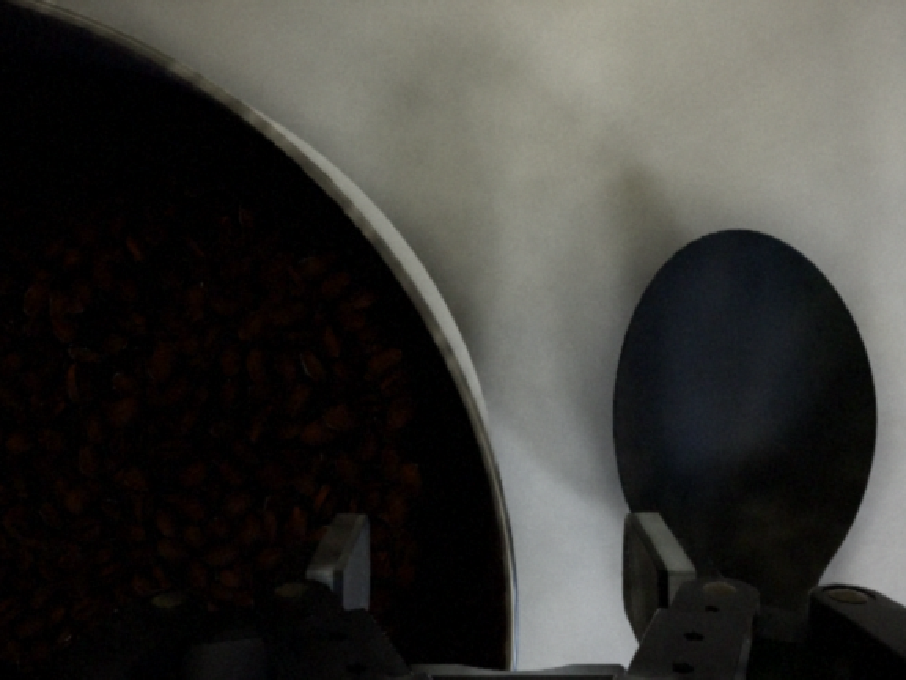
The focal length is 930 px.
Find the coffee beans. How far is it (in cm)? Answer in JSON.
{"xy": [268, 246], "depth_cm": 26.2}
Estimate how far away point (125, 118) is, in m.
0.259
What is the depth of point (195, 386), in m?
0.273
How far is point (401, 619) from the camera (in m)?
0.282
